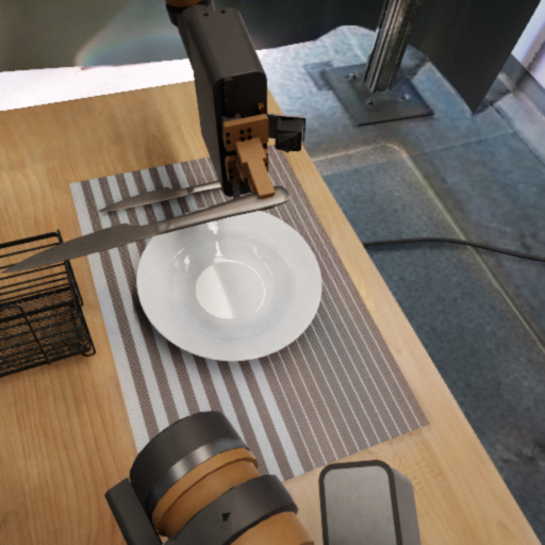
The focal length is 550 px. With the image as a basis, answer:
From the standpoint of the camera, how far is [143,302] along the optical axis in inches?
23.52

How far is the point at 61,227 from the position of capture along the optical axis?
0.689 metres

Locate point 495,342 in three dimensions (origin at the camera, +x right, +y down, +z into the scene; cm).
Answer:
(56.7, 17.7, 140.1)

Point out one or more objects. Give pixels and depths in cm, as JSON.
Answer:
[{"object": "white plate", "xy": [229, 261], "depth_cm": 67.7}, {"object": "black wire cutlery basket", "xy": [75, 299], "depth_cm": 50.8}, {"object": "silver knife", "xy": [85, 245], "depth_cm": 42.2}]

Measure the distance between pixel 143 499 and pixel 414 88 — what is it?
1.939 m

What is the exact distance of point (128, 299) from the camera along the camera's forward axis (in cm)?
64.0

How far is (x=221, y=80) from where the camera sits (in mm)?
428

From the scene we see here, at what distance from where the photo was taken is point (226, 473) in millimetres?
227

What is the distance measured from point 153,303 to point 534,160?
161.7 cm

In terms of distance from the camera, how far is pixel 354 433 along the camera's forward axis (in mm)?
583

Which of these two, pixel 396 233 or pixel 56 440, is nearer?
pixel 56 440

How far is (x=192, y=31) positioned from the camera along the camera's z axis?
0.466 meters

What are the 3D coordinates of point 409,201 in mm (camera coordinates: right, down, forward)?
(407, -211, 1640)

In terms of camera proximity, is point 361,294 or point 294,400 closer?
point 294,400

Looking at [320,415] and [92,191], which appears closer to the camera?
[320,415]

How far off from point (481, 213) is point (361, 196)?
36.7 cm

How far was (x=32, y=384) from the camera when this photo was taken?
0.574m

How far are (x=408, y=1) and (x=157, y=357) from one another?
1.469 meters
